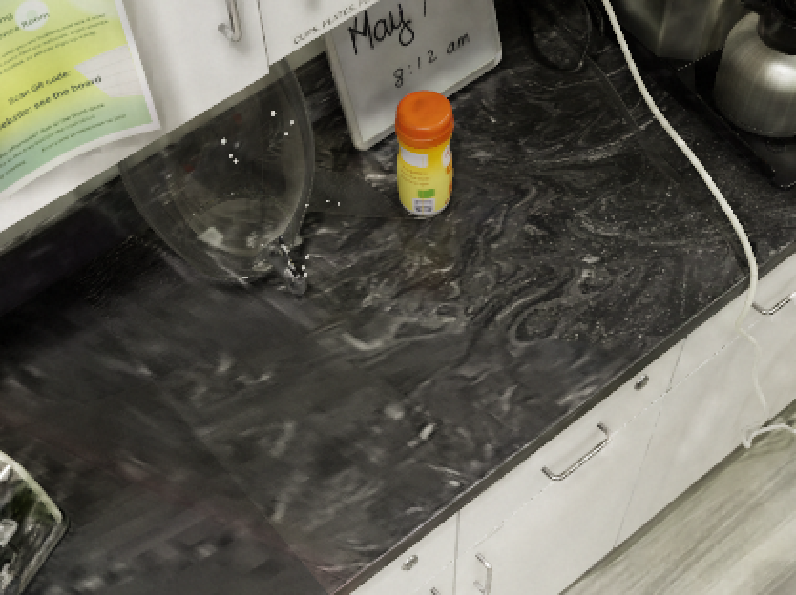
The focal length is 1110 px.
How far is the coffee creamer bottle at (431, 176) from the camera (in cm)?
145.9
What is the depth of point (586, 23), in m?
1.648
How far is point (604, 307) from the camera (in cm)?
140.2
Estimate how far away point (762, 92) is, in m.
1.450
